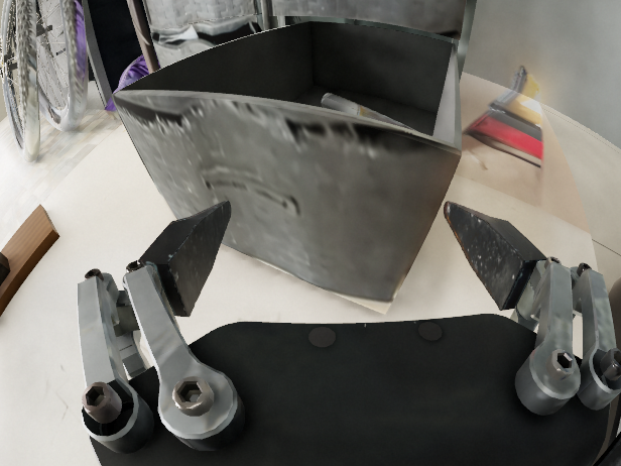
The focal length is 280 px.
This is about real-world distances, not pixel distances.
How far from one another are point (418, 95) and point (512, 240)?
1.594 ft

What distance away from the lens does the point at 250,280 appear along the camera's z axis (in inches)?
11.78

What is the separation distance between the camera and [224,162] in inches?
7.32

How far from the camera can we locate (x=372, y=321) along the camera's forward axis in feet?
0.87

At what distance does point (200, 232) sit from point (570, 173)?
0.69m

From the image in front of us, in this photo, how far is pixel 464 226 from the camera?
0.337 feet

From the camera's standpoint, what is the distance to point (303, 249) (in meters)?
0.23

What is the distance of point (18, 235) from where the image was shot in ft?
1.10

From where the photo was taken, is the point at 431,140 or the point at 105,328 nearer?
the point at 105,328

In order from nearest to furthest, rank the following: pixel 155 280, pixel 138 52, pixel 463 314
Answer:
pixel 155 280 < pixel 463 314 < pixel 138 52

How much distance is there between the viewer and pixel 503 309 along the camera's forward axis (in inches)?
2.93

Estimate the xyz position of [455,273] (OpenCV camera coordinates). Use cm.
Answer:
(16.9, 4.7, 29.2)

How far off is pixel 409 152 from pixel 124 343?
0.420 feet

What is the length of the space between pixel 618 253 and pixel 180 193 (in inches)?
27.67

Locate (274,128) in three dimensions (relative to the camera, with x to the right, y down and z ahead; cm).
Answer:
(-1.9, -5.6, 14.1)

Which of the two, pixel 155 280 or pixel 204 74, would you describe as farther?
pixel 204 74

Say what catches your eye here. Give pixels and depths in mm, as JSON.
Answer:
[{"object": "wheel truing stand", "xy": [19, 260], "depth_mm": 298}, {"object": "mountain bike wheel", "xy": [77, 64], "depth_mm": 382}]

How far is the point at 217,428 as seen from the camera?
2.5cm
